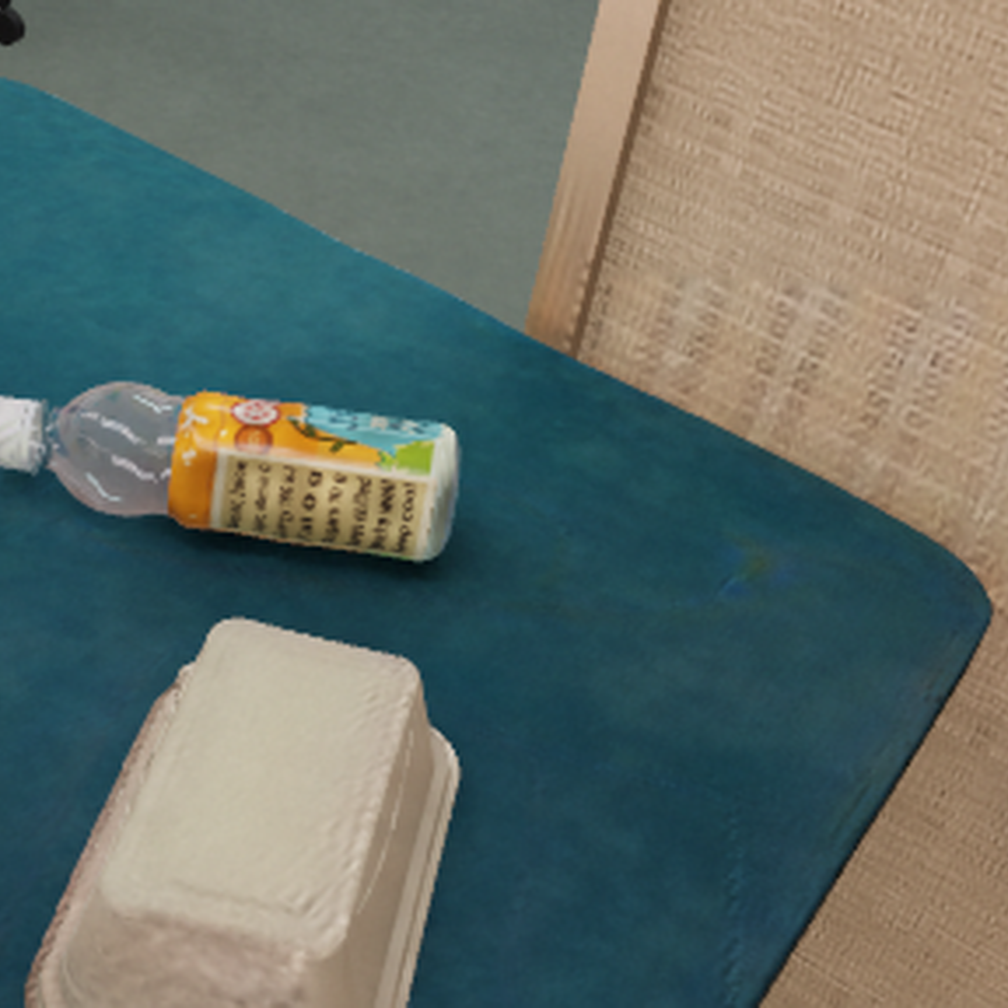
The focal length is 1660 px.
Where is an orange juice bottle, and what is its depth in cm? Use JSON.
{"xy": [218, 446], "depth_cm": 69.2}
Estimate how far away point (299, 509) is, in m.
0.699
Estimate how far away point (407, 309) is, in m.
0.910
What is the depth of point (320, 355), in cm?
85.8
